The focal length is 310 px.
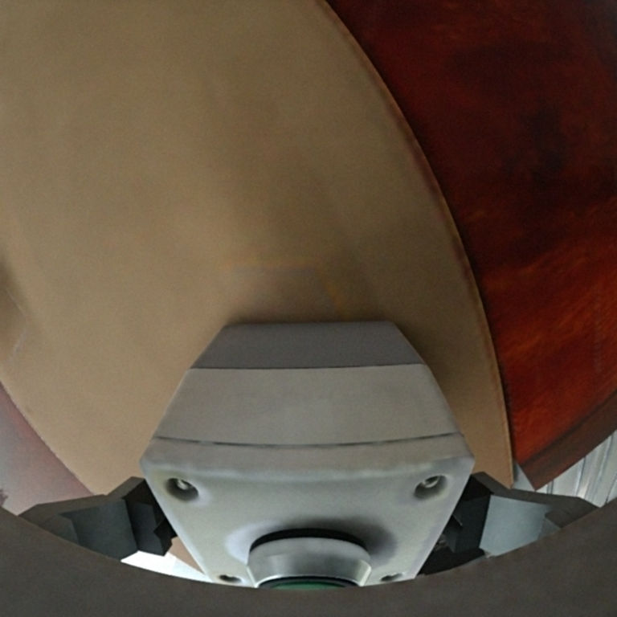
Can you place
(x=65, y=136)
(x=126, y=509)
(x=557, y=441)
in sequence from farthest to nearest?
(x=557, y=441), (x=65, y=136), (x=126, y=509)

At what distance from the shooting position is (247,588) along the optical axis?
0.093 feet

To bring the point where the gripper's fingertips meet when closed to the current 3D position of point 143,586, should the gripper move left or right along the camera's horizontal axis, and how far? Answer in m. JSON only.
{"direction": "left", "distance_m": 0.021}

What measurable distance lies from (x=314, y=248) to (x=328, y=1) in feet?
0.37

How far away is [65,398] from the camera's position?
13.7cm

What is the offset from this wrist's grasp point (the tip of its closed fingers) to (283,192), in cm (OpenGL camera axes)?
(-0.9, 10.0, -2.7)

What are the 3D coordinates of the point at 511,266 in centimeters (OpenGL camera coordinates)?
(9.5, 2.0, -12.2)

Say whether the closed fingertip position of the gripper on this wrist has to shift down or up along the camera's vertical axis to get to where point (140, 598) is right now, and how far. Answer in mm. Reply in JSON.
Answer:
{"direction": "up", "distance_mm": 23}

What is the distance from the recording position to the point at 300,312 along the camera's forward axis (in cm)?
11.9

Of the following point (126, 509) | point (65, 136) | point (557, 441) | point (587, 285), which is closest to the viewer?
point (126, 509)

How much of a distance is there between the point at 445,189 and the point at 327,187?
0.05 meters

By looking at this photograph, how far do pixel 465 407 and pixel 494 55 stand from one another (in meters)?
0.17

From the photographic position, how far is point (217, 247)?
110 millimetres

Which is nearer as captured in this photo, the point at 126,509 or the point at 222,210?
the point at 126,509

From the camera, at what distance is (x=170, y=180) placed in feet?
0.33

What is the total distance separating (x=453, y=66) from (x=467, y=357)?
13.1 centimetres

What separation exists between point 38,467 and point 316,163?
33.4cm

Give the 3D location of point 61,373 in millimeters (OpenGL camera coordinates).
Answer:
(-139, -36, -131)

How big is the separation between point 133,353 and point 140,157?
0.09m

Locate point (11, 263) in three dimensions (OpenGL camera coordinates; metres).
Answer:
(-0.161, 0.025, -0.110)

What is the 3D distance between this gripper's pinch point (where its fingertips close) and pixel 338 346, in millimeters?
52

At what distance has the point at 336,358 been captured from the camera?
88 millimetres

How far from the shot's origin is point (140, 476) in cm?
15.5

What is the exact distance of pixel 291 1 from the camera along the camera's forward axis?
7.7 cm

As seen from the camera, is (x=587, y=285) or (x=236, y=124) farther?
(x=587, y=285)

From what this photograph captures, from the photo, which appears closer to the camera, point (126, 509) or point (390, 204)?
point (126, 509)

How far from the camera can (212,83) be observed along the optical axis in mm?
89
